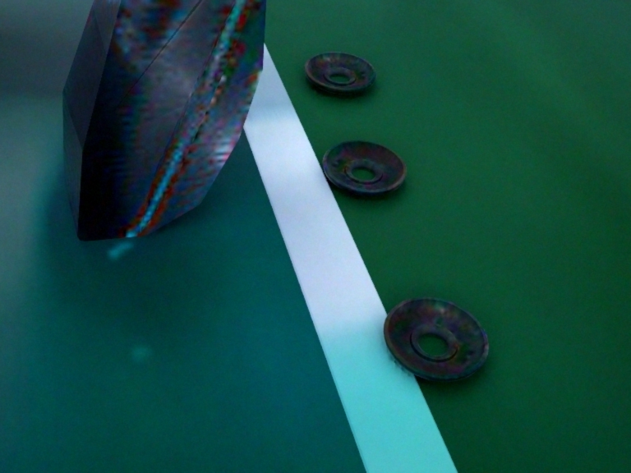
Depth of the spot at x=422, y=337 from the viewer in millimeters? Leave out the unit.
308
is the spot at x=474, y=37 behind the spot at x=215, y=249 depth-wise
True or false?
true
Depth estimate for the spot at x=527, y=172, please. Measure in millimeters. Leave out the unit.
397
